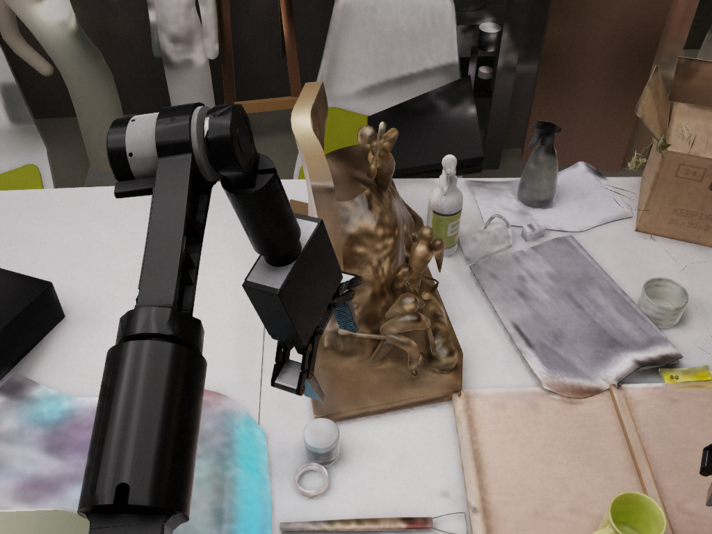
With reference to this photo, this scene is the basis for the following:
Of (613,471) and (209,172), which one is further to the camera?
(613,471)

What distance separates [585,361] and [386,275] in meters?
0.39

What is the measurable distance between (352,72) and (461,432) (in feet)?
4.97

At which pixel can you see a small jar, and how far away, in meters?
(316, 449), 1.176 meters

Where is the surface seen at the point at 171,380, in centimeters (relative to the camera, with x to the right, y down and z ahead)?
(-11.6, 7.2, 47.4)

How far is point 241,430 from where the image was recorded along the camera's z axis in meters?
1.25

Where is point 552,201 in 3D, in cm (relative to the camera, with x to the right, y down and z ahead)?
(43.8, -14.5, 167.7)

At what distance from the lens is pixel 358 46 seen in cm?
240.8

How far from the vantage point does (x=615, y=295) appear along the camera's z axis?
1.46m

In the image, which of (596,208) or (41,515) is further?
(596,208)

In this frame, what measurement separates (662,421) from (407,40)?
5.007 feet

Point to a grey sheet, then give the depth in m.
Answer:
(596, 333), 1.393 m

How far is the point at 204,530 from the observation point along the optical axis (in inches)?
44.18

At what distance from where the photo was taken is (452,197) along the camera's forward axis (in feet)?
4.83

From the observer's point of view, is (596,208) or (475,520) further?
(596,208)

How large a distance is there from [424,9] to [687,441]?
157.8 centimetres

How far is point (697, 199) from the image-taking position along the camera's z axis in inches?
60.21

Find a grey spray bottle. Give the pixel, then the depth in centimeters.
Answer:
(541, 167), 160.9 centimeters

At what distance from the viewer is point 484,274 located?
1507 millimetres

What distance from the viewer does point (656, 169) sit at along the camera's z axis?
1515 mm
